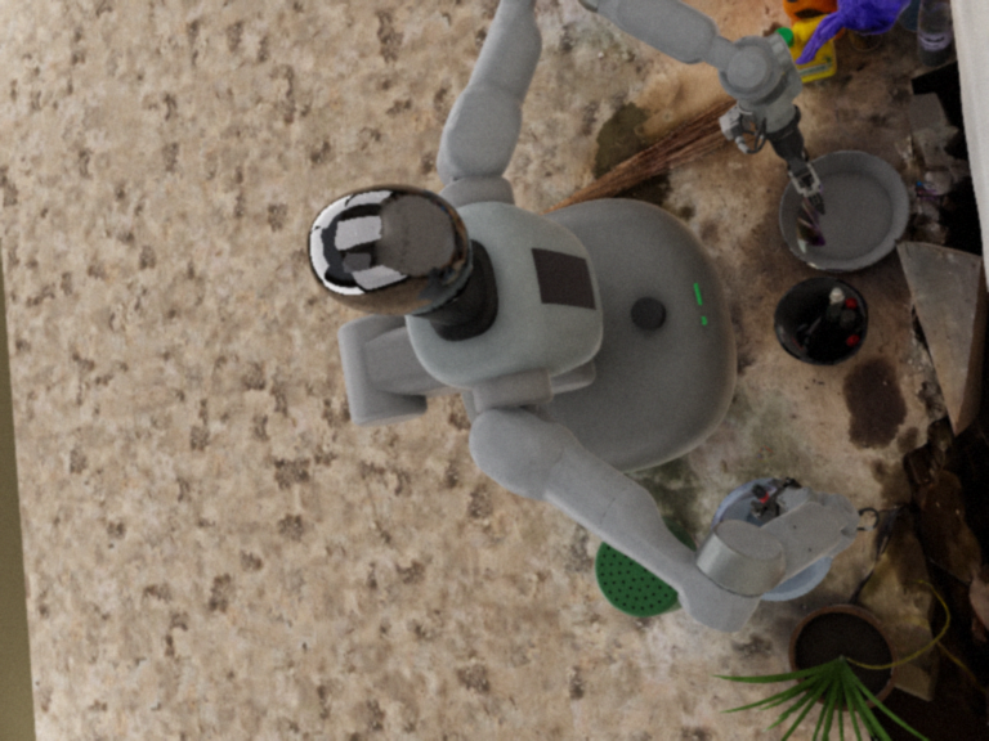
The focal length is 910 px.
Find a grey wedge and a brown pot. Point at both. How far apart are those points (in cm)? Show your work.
Grey wedge: pixel (951, 290), depth ≈ 158.2 cm
Brown pot: pixel (809, 665), depth ≈ 168.3 cm
Difference in the image plane ≈ 72.1 cm
Depth difference = 168.3 − 158.2 = 10.1 cm
Distance = √(difference in the image plane² + depth difference²) = √(72.1² + 10.1²) = 72.8 cm
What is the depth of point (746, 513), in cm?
185.1
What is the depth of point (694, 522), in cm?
191.6
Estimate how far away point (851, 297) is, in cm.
168.2
